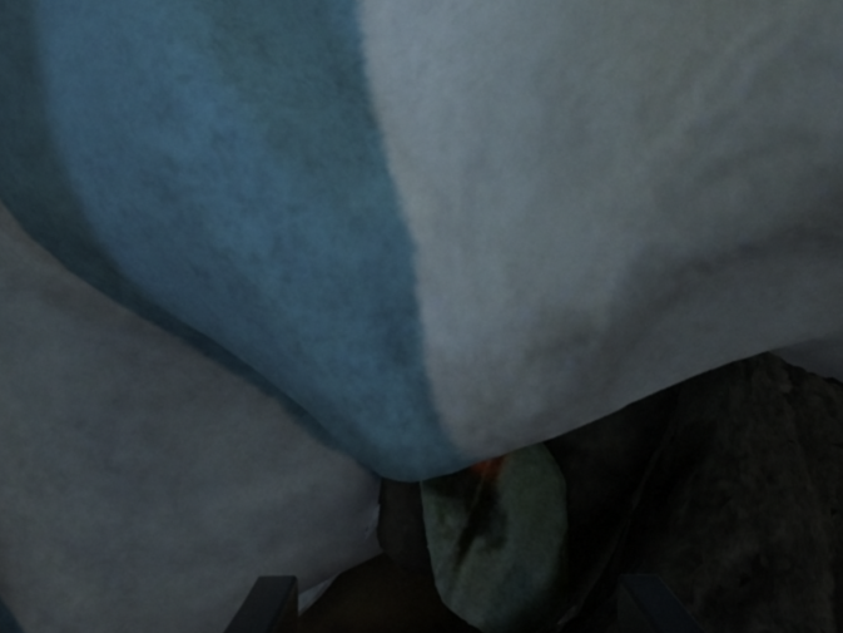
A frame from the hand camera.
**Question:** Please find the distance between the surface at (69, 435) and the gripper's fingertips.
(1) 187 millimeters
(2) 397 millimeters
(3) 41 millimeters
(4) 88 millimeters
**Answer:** 4

